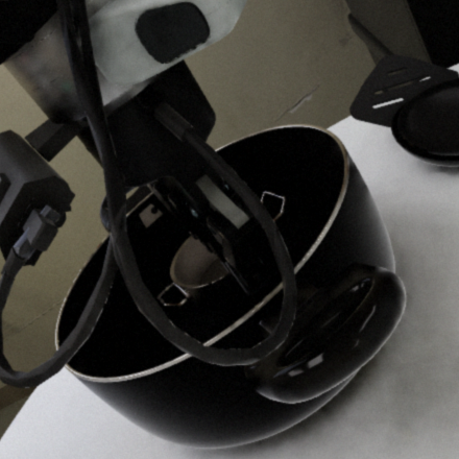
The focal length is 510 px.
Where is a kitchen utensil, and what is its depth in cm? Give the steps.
Location: (384, 119)
Edges: (352, 117), (427, 62)
Size in the image = √((427 - 352)² + (117 - 62)²) = 93 px
Real size ≈ 9.0 cm
Distance from the camera = focal length · real size / size in the image = 510 · 9.0 / 93 = 49.4 cm
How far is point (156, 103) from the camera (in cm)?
26.7
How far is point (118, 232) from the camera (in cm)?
17.1
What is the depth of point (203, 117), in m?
0.29
